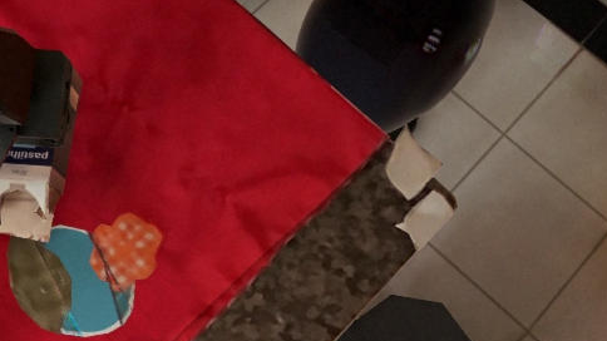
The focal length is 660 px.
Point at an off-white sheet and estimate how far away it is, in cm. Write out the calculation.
Location: (416, 171)
Opposite edges: (391, 147), (426, 182)
Size in the image = √((426 − 391)² + (182 − 147)²) = 49 px
Physical size ≈ 4.7 cm
Distance = focal length × physical size ÷ size in the image = 660 × 4.7 ÷ 49 = 63.3 cm
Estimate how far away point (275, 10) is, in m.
1.521
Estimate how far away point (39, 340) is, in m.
0.565
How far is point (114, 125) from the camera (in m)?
0.620
